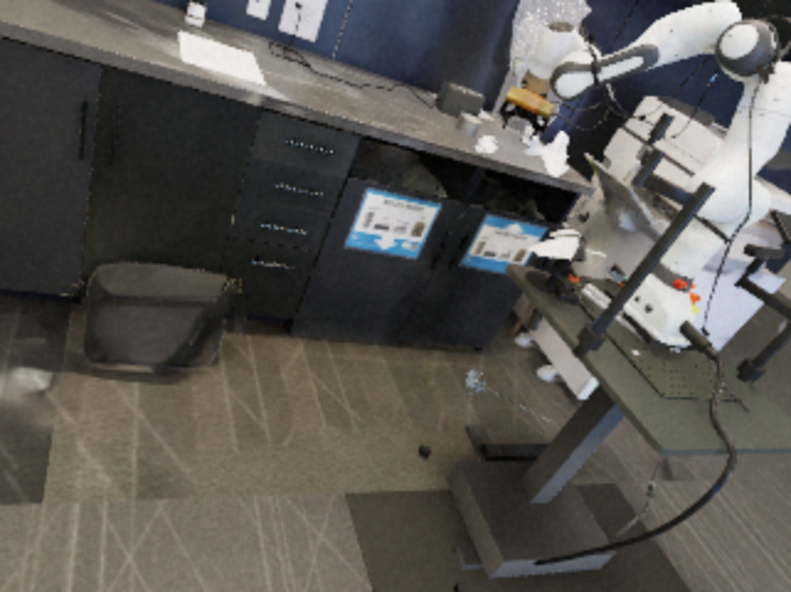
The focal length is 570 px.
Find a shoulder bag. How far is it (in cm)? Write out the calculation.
Pixel: (136, 302)
Opposite edges: (86, 311), (243, 320)
Size in the image = √((243 − 86)² + (320 − 311)²) = 157 px
Physical size ≈ 45.9 cm
Depth = focal length × physical size ÷ size in the image = 570 × 45.9 ÷ 157 = 166.6 cm
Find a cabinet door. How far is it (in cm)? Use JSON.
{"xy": [166, 176], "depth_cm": 162.9}
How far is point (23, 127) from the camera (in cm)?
143.8
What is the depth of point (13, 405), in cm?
152.7
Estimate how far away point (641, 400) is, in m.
1.23
